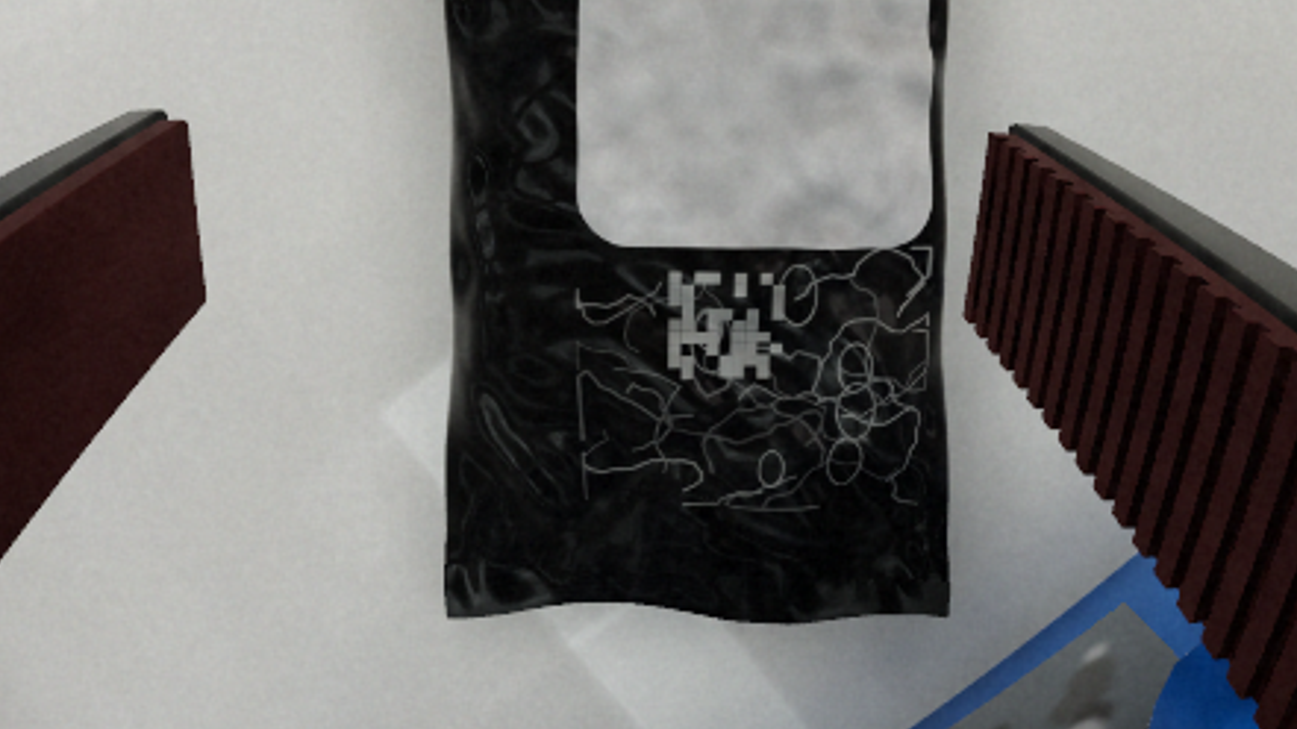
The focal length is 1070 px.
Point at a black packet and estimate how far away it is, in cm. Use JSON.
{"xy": [736, 442], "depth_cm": 15.2}
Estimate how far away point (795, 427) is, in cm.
15.2
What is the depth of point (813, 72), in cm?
14.1
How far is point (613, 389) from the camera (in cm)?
15.0
